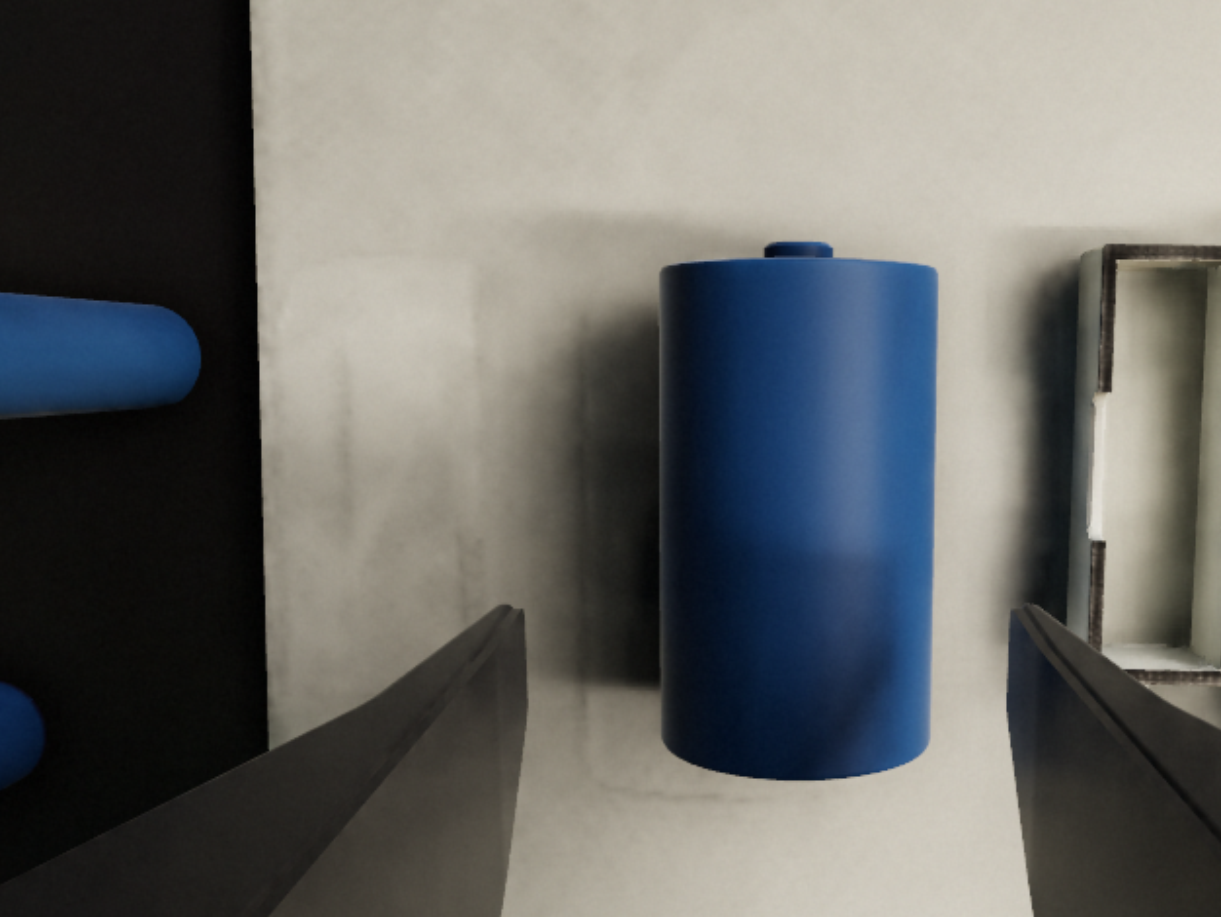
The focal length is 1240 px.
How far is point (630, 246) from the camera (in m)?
0.167
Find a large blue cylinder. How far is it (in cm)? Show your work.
Location: (755, 683)
Opposite edges: (798, 242), (798, 780)
Span in pixels = 780 − 242 = 538 px
Real span ≈ 5.9 cm
Depth = focal length × real span ÷ span in pixels = 1240 × 5.9 ÷ 538 = 13.6 cm
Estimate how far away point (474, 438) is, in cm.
17.0
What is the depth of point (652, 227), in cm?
16.6
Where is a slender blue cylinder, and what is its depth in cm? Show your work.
Location: (38, 346)
Opposite edges: (14, 294), (14, 417)
Span in pixels = 417 − 294 = 123 px
Real span ≈ 1.4 cm
Depth = focal length × real span ÷ span in pixels = 1240 × 1.4 ÷ 123 = 14.1 cm
